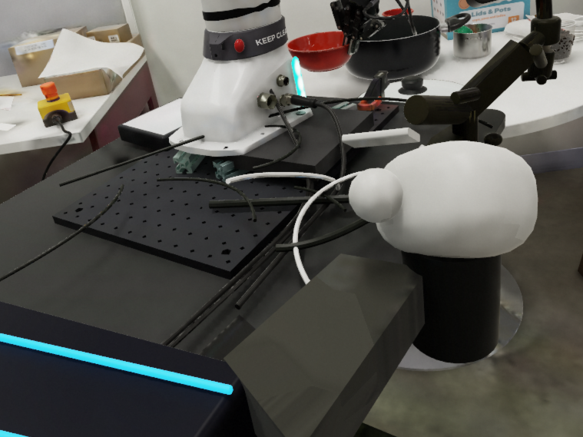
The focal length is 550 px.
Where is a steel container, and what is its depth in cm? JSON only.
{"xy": [475, 47], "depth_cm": 133.8}
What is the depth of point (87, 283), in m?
0.602
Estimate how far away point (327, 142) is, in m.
0.707
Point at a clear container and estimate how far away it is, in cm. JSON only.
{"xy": [568, 30], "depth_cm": 119.1}
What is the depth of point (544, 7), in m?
0.666
